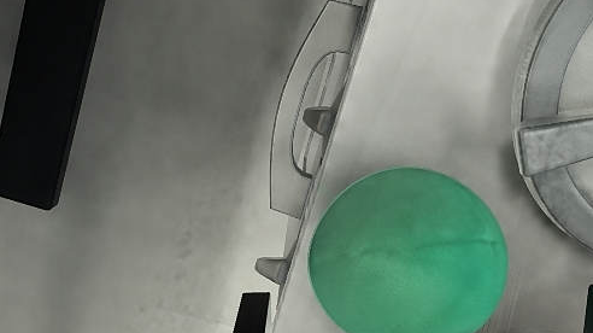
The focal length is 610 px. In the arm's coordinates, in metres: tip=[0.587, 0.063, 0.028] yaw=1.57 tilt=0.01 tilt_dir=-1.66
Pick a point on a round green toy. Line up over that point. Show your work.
Round green toy: at (407, 257)
Going straight down, the gripper lands at: (413, 286)
Offset right in the picture ≈ -0.002 m
Offset up in the picture ≈ 0.009 m
Picture right, in the arm's axes = (cos(yaw), sin(yaw)) = (cos(1.57), sin(1.57)) = (0.001, 1.000)
Picture up, in the arm's axes = (-sin(yaw), cos(yaw)) = (-1.000, 0.001)
Move = offset right · picture right + offset up · picture up = -0.002 · (0.001, 1.000) + 0.009 · (-1.000, 0.001) = (-0.009, -0.002) m
Target = tip + move = (0.587, 0.063) + (-0.009, -0.002) = (0.578, 0.061) m
Length of the move = √((-0.009)² + (-0.002)²) = 0.009 m
Lined up before the move (within 0.02 m)? 0.009 < 0.02, so yes
